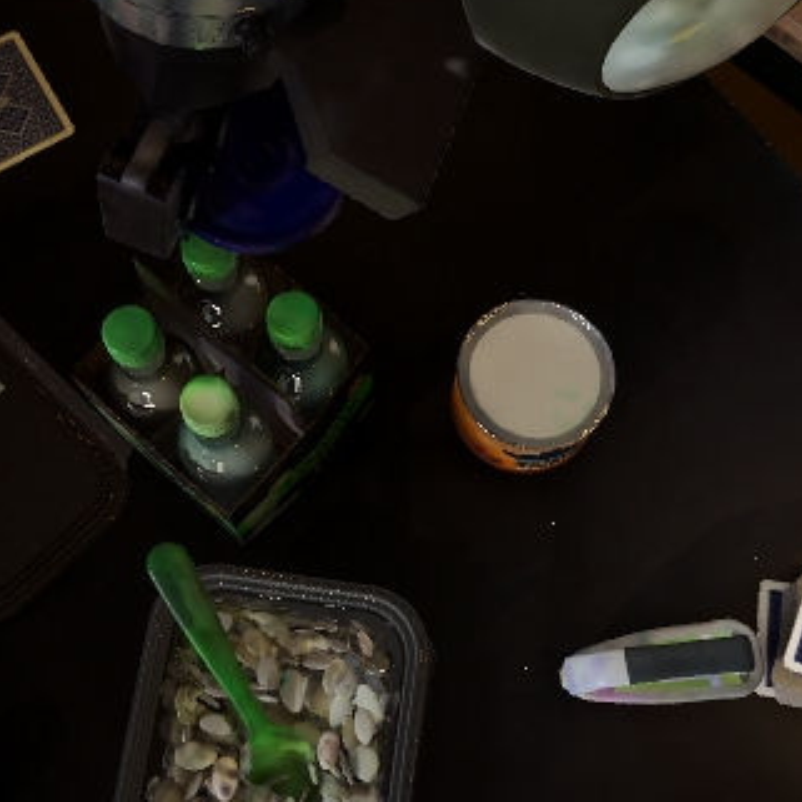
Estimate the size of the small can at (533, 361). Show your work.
Real size ≈ 10.0 cm
Endpoints: (533, 300), (533, 474)
Size in the image = 474 − 300 = 174 px
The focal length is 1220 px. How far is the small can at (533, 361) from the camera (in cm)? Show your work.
Distance from the camera = focal length × real size ÷ size in the image = 1220 × 10.0 ÷ 174 = 70.1 cm
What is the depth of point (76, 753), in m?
0.662
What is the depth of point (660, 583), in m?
0.688
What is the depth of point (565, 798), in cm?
65.2
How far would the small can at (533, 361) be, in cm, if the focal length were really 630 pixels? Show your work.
Distance from the camera = focal length × real size ÷ size in the image = 630 × 10.0 ÷ 174 = 36.2 cm
